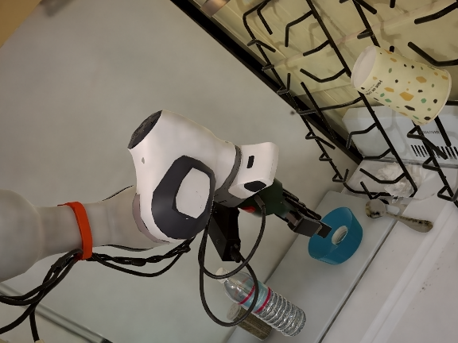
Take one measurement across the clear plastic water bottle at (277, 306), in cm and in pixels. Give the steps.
Physical span ≈ 5.6 cm
Edges: (267, 323), (284, 297)
Span in the image = √((284 − 267)² + (323 − 297)²) = 31 px
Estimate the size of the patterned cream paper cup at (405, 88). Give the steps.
Physical span ≈ 13.0 cm
Edges: (352, 70), (445, 102)
Span in the image = √((445 − 352)² + (102 − 70)²) = 98 px
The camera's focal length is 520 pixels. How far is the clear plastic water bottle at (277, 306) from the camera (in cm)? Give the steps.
Depth = focal length × physical span / span in the image = 520 × 5.6 / 31 = 93.9 cm
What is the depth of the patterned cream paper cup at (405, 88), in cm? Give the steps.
Depth = focal length × physical span / span in the image = 520 × 13.0 / 98 = 69.0 cm
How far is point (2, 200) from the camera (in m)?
0.534
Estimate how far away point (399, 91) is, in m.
0.656
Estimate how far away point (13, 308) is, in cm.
97.6
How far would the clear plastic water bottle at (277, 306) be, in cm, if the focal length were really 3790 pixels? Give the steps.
Depth = focal length × physical span / span in the image = 3790 × 5.6 / 31 = 684.6 cm
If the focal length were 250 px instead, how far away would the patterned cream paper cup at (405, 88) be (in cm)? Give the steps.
Depth = focal length × physical span / span in the image = 250 × 13.0 / 98 = 33.2 cm
